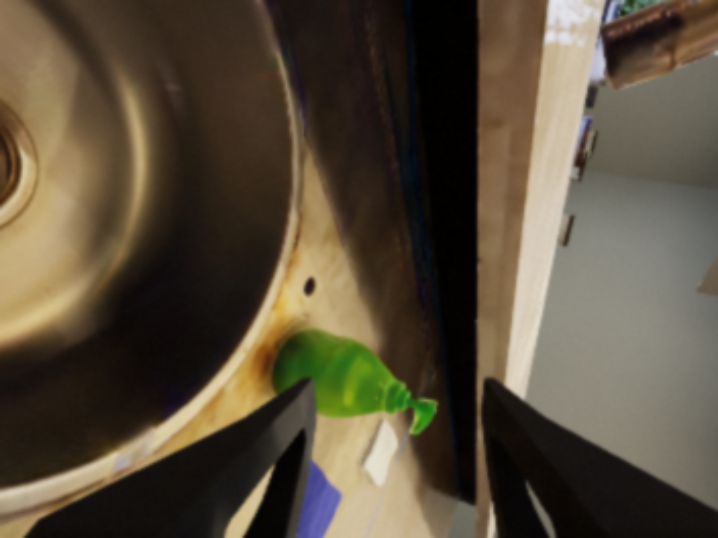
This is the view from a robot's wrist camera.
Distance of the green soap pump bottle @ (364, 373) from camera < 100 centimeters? Yes
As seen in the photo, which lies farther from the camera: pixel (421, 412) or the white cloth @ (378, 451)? Given pixel (421, 412) and the white cloth @ (378, 451), the farther one from the lens is the white cloth @ (378, 451).
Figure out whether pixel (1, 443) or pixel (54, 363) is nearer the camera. In this photo, of pixel (54, 363) and pixel (1, 443), the one closer to the camera is pixel (1, 443).
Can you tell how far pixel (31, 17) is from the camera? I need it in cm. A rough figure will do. The distance between the lens and pixel (31, 17) is 39 centimeters.
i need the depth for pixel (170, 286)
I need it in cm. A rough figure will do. From the look of it, pixel (170, 286) is 48 centimeters from the camera.
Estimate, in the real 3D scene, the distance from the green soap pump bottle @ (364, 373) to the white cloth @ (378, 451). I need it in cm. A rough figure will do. The vector from the green soap pump bottle @ (364, 373) to the white cloth @ (378, 451) has a length of 44 centimeters.
